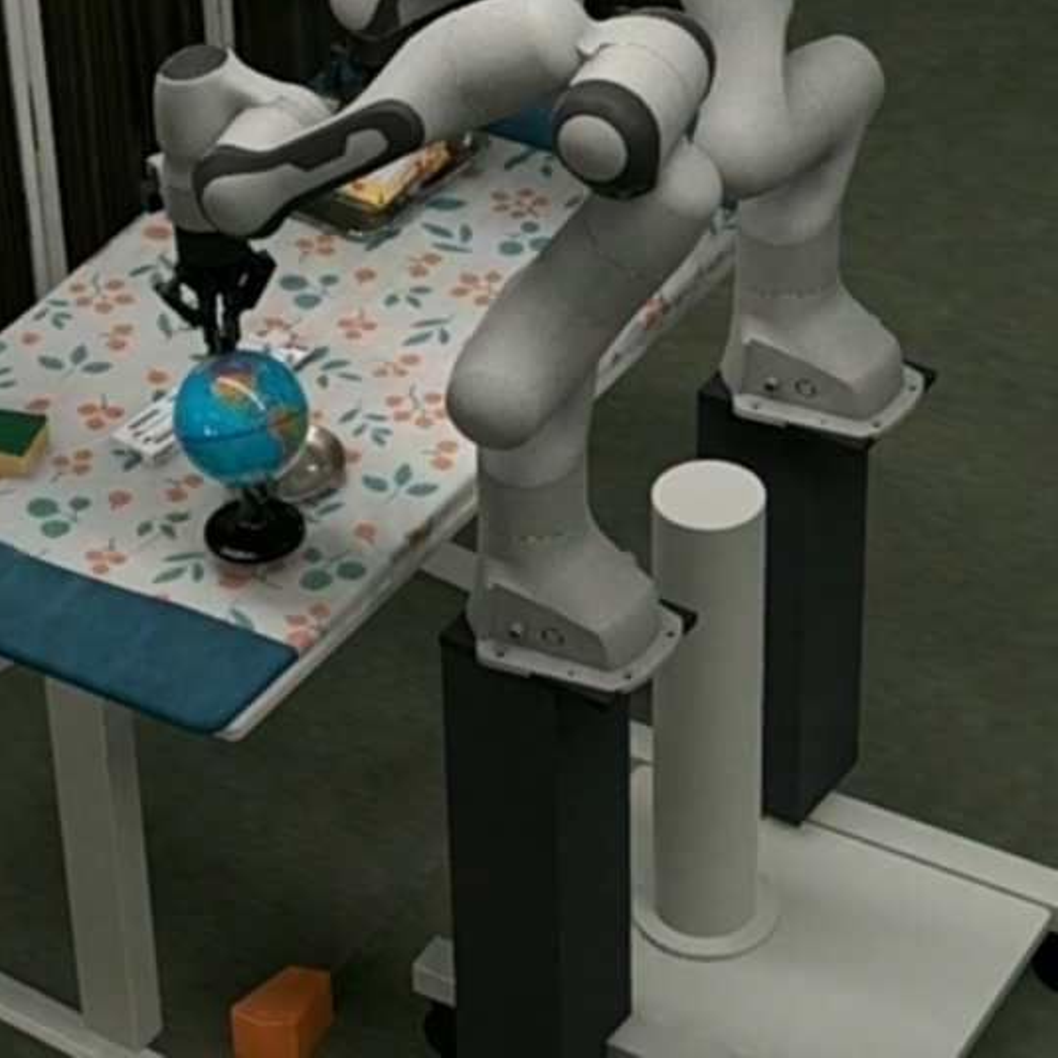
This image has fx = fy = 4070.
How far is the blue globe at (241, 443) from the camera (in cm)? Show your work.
Actual size ≈ 23.4 cm
Edges: (241, 348), (241, 563)
Size in pixels = 563 - 348 = 215 px
Distance from the camera = focal length × actual size / size in pixels = 4070 × 23.4 / 215 = 443.0 cm
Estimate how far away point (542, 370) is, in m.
3.88
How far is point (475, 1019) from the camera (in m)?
4.46
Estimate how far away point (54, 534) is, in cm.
433.4
